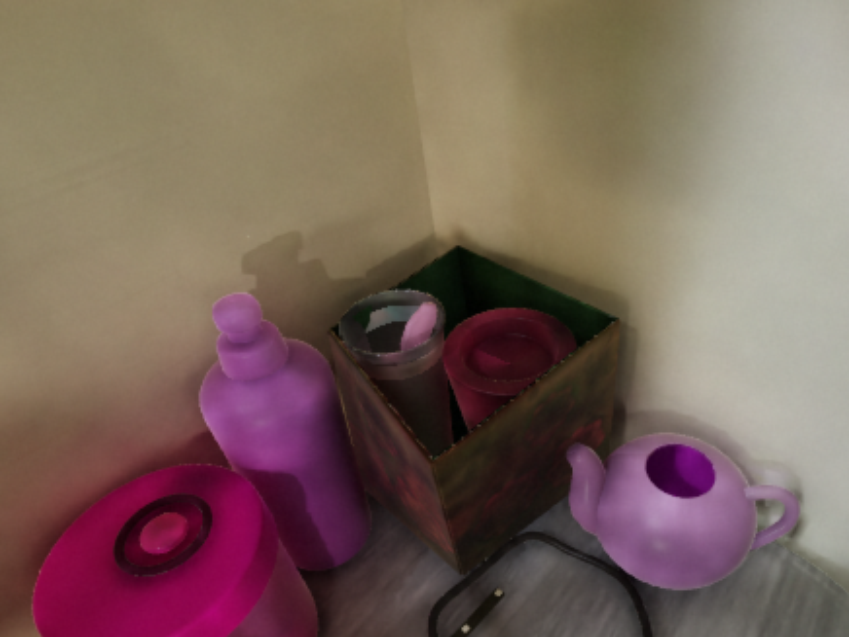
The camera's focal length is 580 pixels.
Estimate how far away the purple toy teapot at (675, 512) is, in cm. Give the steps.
Actual size ≈ 10.5 cm
Opposite edges: (567, 450), (747, 554)
Apparent size = √((747 − 567)² + (554 − 450)²) = 208 px
Distance from the camera = focal length × actual size ÷ apparent size = 580 × 10.5 ÷ 208 = 29.3 cm
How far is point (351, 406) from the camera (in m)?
0.327
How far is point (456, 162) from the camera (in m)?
0.336
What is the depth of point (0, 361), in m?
0.216
